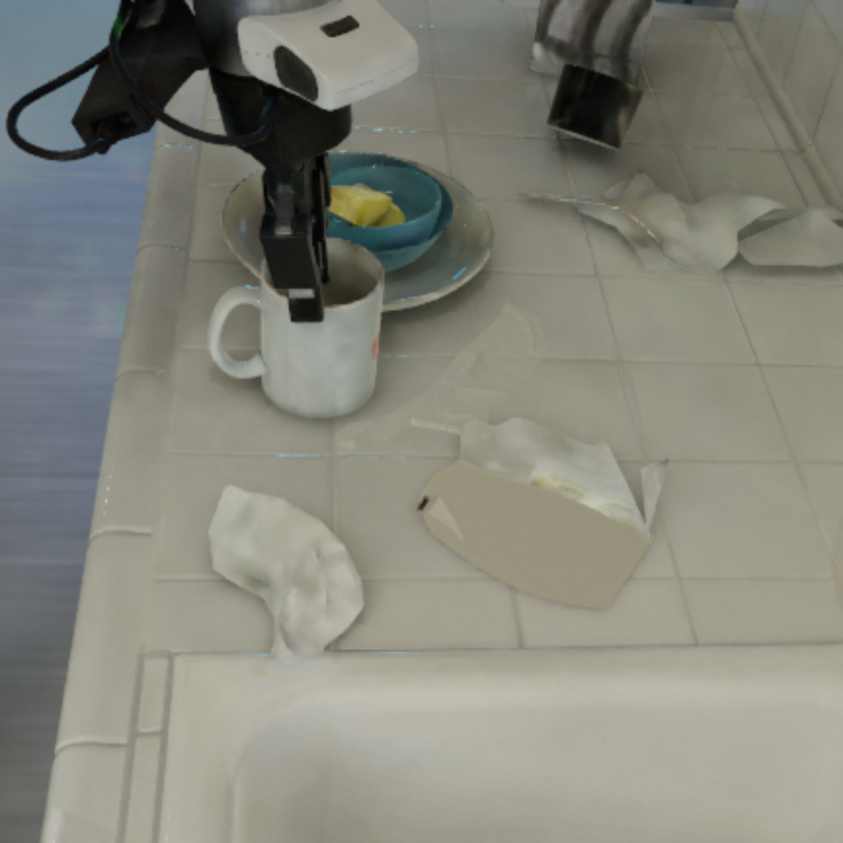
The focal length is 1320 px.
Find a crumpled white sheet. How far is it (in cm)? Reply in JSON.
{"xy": [832, 242], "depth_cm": 117.1}
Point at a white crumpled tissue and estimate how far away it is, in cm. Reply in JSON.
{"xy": [264, 541], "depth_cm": 81.1}
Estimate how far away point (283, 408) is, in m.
0.935
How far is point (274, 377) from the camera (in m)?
0.923
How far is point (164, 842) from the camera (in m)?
0.680
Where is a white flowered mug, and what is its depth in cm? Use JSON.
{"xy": [346, 342], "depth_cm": 89.5}
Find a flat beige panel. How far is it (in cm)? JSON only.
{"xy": [484, 512], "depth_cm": 88.6}
